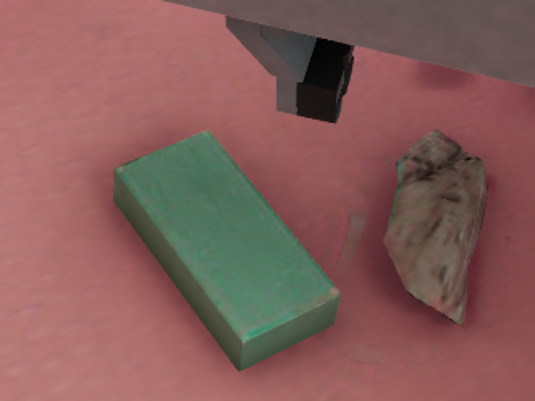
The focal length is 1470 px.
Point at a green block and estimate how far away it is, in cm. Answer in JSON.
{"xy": [196, 193], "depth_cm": 37.1}
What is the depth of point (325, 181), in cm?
39.7
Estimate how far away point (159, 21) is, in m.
0.431
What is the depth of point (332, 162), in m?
0.402
